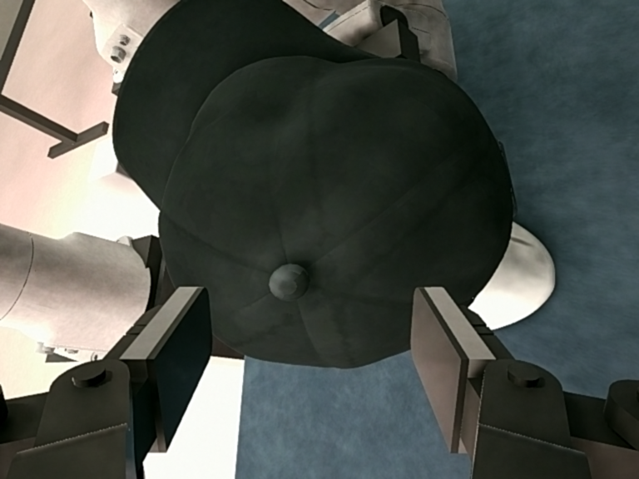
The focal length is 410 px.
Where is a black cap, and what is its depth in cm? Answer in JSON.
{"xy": [255, 125], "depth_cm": 17.2}
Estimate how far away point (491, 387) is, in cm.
6.8
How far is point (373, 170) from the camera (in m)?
0.156
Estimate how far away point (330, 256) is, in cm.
16.2
